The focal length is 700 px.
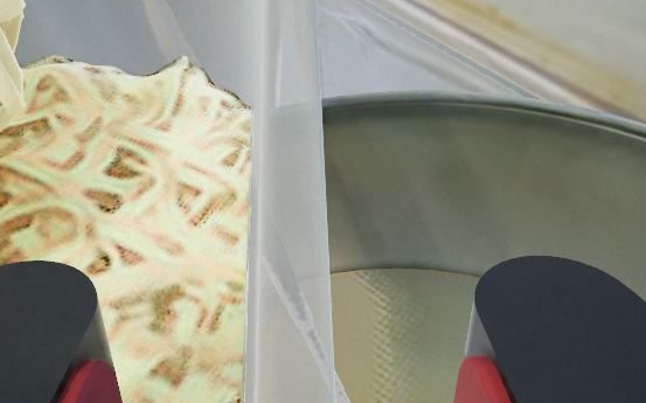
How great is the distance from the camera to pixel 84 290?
10.8 centimetres

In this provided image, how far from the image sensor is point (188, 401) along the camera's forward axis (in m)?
0.16

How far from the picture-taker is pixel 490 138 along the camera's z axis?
30.7 cm

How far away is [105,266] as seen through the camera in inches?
6.79

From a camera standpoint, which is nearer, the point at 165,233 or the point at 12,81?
the point at 12,81

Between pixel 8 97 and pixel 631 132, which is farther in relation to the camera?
pixel 631 132

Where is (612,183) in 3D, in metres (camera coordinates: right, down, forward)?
(0.125, -0.008, 0.304)

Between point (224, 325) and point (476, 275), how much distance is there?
0.855 feet

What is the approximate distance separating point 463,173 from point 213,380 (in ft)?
0.66

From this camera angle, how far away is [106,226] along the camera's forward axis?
7.23 inches

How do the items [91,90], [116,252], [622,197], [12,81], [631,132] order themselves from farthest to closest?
[622,197] → [631,132] → [91,90] → [116,252] → [12,81]

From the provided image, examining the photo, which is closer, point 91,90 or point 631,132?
point 91,90

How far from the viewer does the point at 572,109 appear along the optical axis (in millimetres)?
290

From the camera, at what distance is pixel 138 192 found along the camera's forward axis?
0.19m

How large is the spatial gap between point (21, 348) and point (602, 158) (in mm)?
256

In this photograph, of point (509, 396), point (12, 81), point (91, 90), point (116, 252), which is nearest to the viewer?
point (509, 396)

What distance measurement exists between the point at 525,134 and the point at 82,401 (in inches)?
9.60

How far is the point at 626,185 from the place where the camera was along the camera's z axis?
300 millimetres

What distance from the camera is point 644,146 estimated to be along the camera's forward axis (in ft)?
0.92

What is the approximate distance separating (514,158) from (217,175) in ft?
0.54

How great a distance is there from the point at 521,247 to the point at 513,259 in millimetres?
267

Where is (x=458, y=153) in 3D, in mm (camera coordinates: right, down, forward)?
(62, -22, 320)

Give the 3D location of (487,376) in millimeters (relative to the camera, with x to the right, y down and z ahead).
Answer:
(23, 24, 96)
